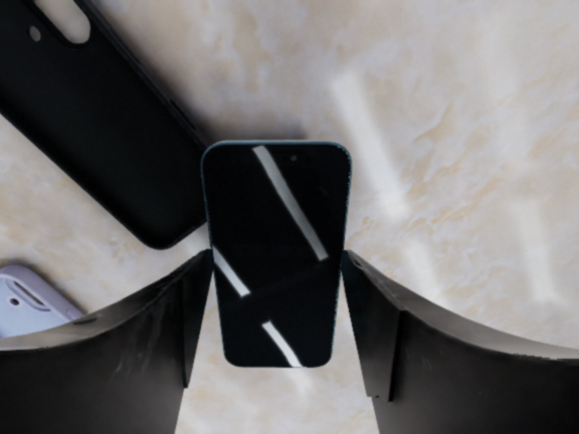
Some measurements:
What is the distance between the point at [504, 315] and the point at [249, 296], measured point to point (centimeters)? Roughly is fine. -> I get 22 cm.
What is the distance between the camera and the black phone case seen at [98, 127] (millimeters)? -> 143 mm or so.
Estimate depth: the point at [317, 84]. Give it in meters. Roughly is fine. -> Depth: 0.15 m.
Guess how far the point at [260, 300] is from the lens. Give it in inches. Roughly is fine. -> It's roughly 6 in from the lens.
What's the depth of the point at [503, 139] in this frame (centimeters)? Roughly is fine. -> Approximately 17 cm.
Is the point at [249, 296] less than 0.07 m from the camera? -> no
